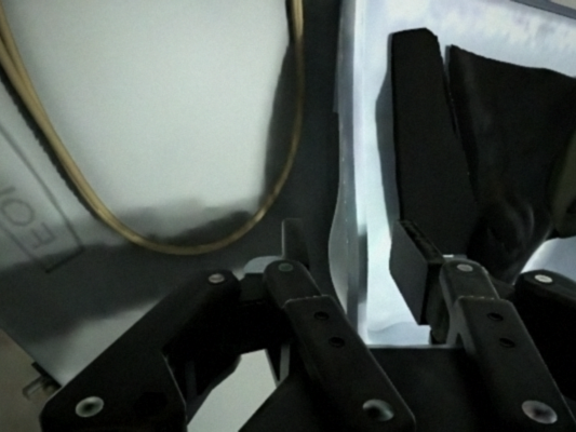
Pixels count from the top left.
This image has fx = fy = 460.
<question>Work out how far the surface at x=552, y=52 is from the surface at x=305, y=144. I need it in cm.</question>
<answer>They're about 15.1 cm apart.</answer>
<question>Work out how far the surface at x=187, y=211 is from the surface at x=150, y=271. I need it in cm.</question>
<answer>They're about 2.6 cm apart.</answer>
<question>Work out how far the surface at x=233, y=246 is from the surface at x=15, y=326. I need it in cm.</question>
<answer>They're about 8.0 cm apart.</answer>
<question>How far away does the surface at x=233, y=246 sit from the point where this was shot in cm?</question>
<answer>The camera is 18.4 cm from the surface at x=233, y=246.</answer>
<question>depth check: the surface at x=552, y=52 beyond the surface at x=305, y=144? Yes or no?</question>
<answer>Yes.</answer>
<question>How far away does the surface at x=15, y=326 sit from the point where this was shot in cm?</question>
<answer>14.6 cm or so.</answer>
